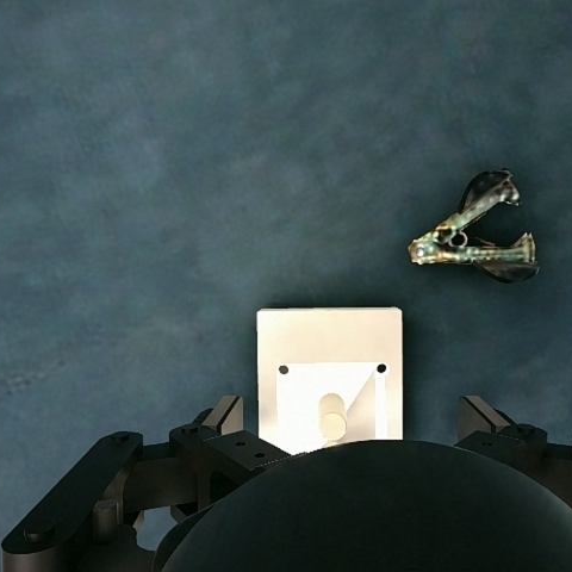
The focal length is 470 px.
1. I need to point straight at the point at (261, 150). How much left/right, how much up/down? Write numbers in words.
thirty-seven millimetres to the left and one hundred ten millimetres up
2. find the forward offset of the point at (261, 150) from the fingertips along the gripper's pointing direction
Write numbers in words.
twelve millimetres
